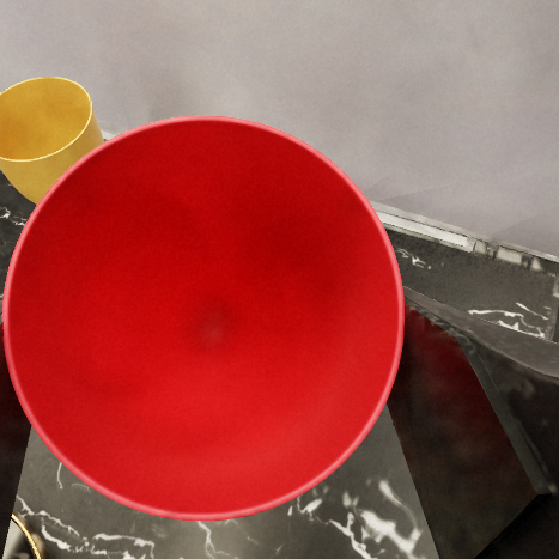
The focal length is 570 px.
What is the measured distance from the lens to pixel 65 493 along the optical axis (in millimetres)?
433

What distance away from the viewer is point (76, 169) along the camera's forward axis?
0.119 m

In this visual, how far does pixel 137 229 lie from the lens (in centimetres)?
17.6

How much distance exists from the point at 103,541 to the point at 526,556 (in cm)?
39.0

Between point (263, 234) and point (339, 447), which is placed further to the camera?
point (263, 234)

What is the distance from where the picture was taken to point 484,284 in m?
0.515

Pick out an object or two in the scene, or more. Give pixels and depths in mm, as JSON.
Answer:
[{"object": "red wine glass", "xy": [278, 287], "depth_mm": 201}]

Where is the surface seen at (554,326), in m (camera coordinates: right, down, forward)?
(0.223, 0.036, 0.498)

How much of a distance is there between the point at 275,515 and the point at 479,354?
0.366 m

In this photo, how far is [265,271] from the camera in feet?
0.662

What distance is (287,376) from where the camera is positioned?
0.620ft

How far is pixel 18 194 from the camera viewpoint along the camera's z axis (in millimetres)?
562

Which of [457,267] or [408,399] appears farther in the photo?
[457,267]

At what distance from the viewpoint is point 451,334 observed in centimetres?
10.3

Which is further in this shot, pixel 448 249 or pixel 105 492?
pixel 448 249

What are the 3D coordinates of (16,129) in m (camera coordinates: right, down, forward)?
(-0.209, -0.119, 0.429)

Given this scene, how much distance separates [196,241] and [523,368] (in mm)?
130

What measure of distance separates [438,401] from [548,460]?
0.030 m
